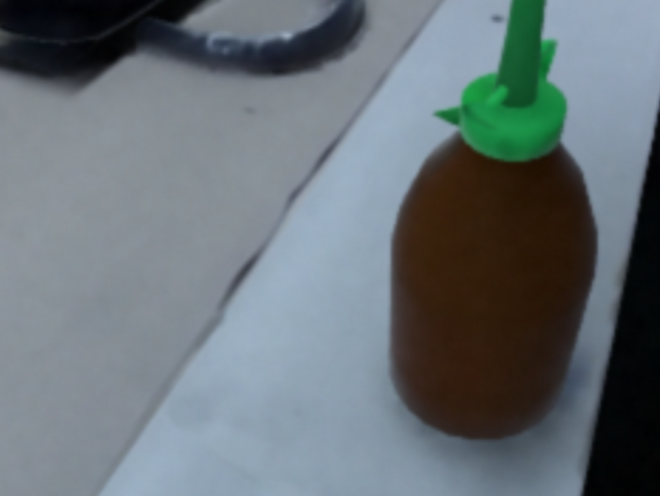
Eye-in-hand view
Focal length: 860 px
Could you check which is nearer to the camera, point (160, 148) or the brown glue bottle located at (514, 256)? the brown glue bottle located at (514, 256)
Could you check which is nearer to the camera, point (242, 145) or point (522, 179)? point (522, 179)
Could you check which is nearer to the camera, point (32, 432) or point (97, 265)? point (32, 432)
Distance of point (383, 1) from the lens? 47.7 centimeters
Estimate the camera's range to point (372, 66). 43.4 centimeters
